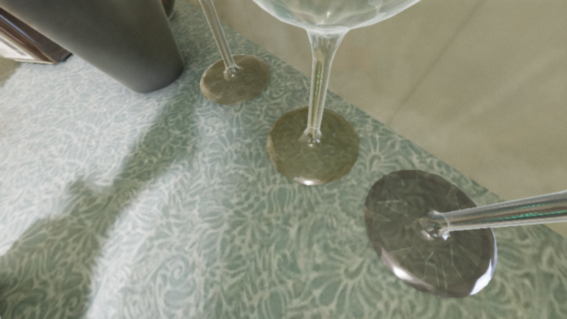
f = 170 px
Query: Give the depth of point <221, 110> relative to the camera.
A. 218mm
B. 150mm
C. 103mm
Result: B
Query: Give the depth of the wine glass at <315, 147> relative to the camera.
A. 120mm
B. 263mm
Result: A
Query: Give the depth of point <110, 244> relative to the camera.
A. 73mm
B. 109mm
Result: B
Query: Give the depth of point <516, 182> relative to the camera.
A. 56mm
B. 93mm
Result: B
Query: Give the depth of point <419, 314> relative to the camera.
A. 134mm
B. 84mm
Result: B
